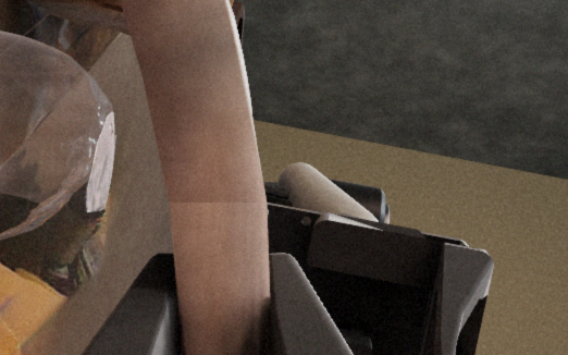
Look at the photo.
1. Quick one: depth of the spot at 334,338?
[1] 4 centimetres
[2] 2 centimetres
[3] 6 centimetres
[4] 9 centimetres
[4]
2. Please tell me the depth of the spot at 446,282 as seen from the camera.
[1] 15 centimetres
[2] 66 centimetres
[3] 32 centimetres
[3]
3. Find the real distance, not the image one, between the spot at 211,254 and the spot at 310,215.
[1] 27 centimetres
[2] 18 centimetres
[1]
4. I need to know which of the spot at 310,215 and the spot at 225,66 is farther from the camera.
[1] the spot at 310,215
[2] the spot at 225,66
[1]
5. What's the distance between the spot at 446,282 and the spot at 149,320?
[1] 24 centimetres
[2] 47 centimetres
[1]
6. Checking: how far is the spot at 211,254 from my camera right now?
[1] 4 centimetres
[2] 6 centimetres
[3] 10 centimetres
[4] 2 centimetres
[3]
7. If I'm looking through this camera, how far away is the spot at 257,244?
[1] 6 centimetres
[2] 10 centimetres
[2]
